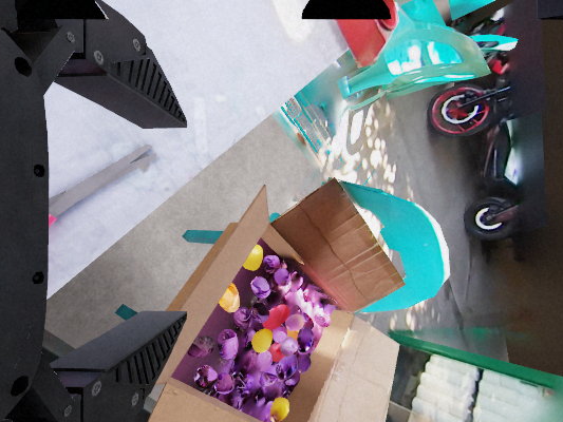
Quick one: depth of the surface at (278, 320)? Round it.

Roughly 61 cm from the viewpoint.

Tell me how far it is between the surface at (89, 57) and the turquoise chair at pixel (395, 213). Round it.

Around 54 cm.

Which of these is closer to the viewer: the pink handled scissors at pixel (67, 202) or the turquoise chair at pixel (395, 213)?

Looks like the pink handled scissors.

